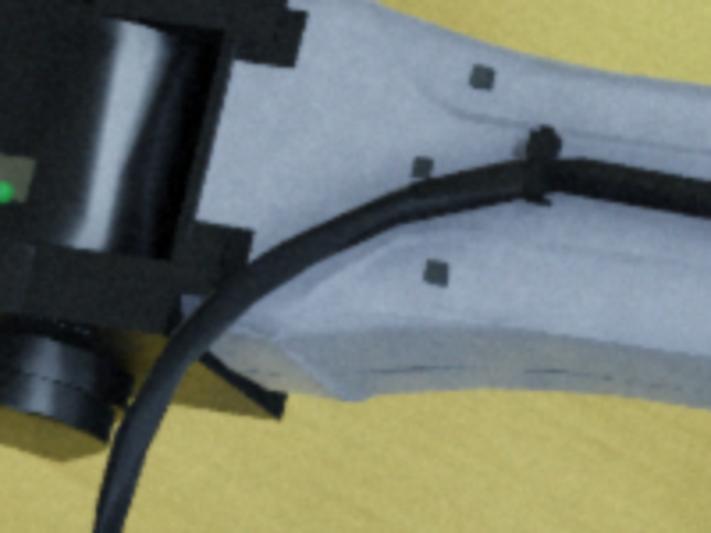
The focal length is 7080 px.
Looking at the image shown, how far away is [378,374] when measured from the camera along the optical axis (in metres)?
1.191

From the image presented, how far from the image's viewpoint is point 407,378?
1.193 meters

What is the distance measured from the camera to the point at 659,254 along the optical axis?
1147 mm

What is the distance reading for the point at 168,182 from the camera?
1193 millimetres

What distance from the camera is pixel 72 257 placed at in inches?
46.50

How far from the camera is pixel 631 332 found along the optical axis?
45.25 inches

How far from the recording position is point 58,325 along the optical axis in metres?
1.183

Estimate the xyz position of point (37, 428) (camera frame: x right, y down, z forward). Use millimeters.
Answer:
(-54, 28, 1205)

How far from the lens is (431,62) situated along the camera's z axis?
1172 mm

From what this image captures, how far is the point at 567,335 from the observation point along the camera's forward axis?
1155 mm
